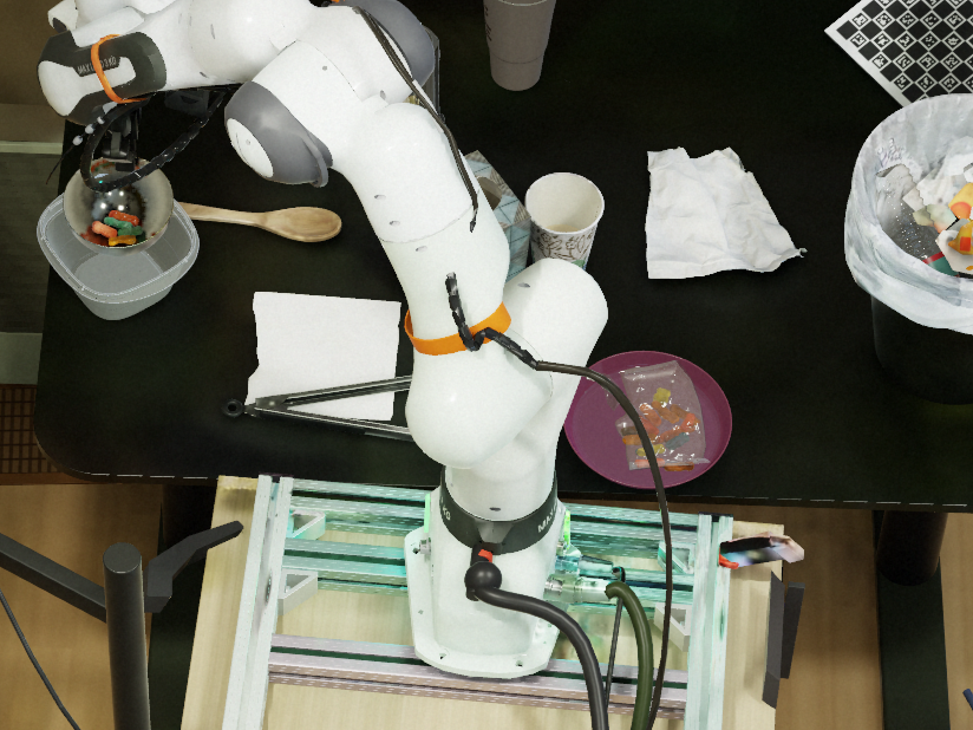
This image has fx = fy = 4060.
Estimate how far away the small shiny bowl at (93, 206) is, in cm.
443.2
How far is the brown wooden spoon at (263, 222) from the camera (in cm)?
467.8
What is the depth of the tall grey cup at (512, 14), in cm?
476.6
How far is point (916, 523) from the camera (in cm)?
511.8
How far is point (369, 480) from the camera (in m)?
4.44
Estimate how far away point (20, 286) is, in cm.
529.8
